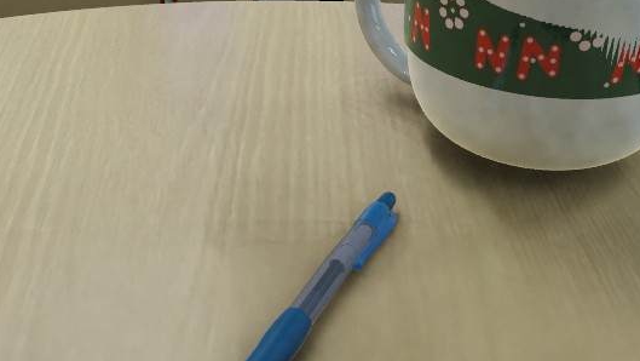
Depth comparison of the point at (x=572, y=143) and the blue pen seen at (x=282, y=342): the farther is the point at (x=572, y=143).
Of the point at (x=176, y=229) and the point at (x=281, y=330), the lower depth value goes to the point at (x=281, y=330).
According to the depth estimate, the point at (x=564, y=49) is 0.349 metres from the camera.
